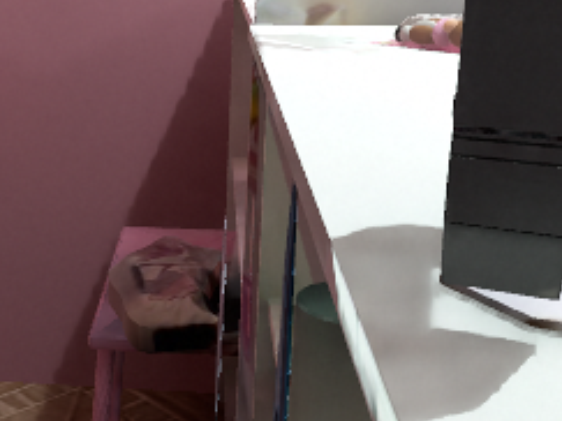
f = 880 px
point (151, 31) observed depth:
1.89 meters.
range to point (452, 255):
0.22 meters.
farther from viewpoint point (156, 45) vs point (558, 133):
Point (156, 45).
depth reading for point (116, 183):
1.99 meters.
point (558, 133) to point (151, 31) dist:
1.78 meters.
